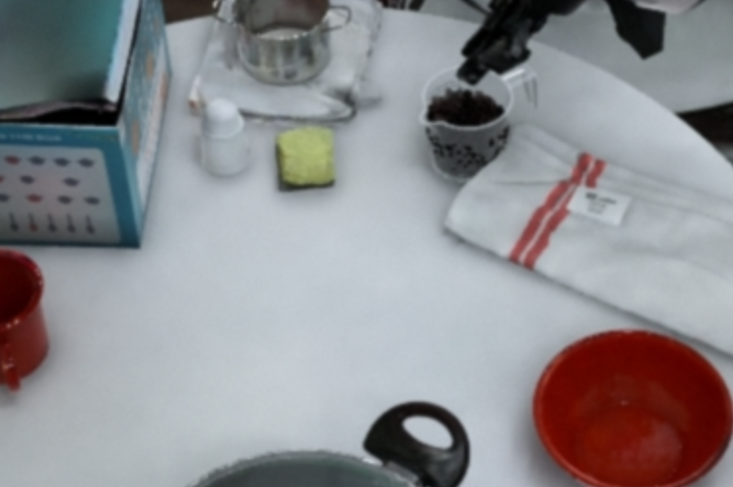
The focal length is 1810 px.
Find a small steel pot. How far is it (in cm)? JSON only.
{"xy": [274, 52], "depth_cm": 172.3}
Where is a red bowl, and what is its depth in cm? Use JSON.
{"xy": [650, 392], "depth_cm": 152.4}
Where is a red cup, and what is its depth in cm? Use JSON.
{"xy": [0, 341], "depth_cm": 147.1}
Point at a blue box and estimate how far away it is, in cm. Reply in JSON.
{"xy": [16, 76], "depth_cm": 151.0}
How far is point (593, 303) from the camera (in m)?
1.601
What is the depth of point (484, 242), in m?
1.632
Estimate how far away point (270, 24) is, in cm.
181.2
